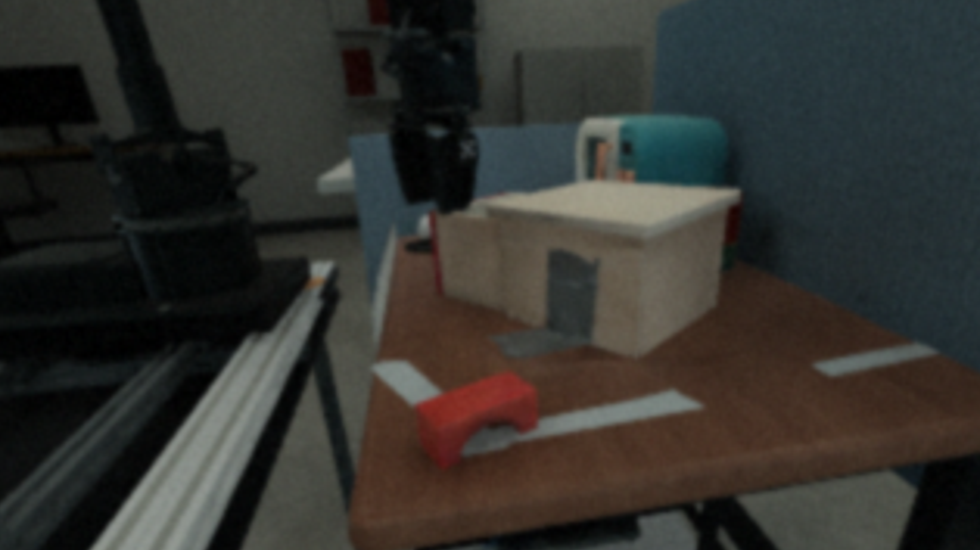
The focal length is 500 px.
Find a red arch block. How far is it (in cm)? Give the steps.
Location: (437, 421)
Endpoints: (420, 440), (534, 394)
Span in pixels = sqrt((534 - 420)^2 + (440 - 394)^2) = 123 px
Physical span: about 6.6 cm
Distance = focal length * physical span / span in pixels = 500 * 6.6 / 123 = 26.8 cm
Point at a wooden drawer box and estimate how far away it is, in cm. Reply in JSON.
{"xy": [658, 275], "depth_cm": 35.4}
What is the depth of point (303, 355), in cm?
45.7
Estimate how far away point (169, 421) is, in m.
0.378
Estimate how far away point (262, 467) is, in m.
0.322
